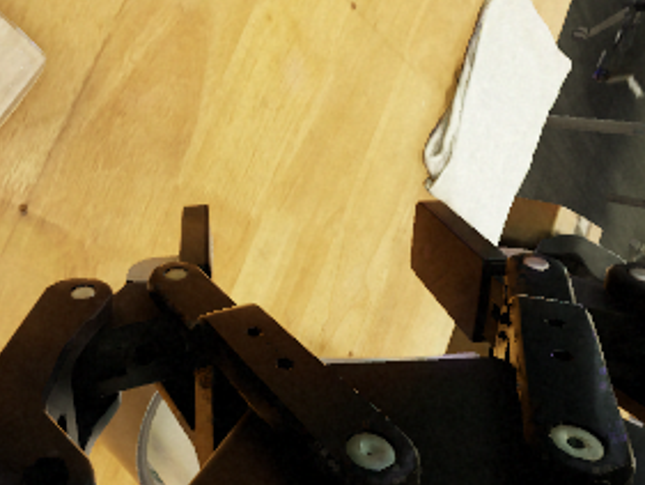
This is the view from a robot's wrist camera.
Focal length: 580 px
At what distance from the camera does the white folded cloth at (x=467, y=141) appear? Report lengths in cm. 52.0 centimetres
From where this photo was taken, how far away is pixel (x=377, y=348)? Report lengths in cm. 52.2 centimetres
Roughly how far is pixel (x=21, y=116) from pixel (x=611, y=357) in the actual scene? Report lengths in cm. 23.5 centimetres
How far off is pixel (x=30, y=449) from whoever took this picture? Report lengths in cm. 7.4 centimetres
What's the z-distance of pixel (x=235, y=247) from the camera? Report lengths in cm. 36.8 centimetres
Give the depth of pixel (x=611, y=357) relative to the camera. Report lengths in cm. 13.6 centimetres
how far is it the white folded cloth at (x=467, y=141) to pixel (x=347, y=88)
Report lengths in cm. 15.0 centimetres
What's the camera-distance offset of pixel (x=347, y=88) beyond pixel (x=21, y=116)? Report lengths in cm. 16.9 centimetres
